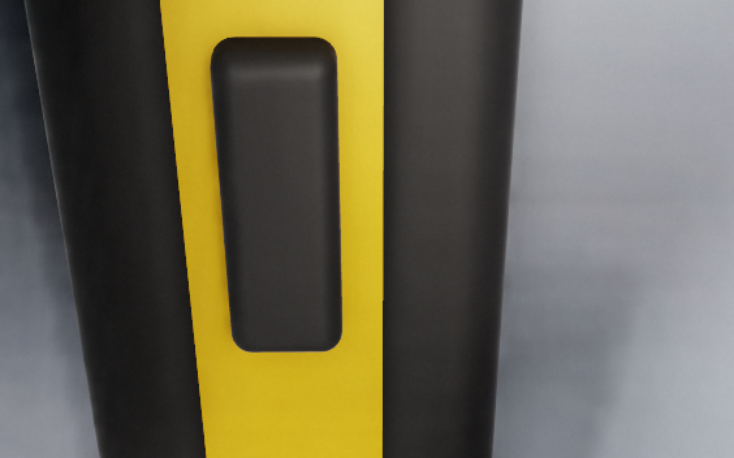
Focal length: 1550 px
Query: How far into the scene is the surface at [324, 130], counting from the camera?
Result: 0.099 metres
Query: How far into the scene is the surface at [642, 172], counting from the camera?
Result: 0.128 metres
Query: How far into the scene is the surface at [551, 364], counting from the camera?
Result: 0.141 metres
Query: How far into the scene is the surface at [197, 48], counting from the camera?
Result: 0.099 metres
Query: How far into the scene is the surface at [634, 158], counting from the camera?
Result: 0.127 metres
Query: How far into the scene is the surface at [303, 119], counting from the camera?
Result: 0.099 metres
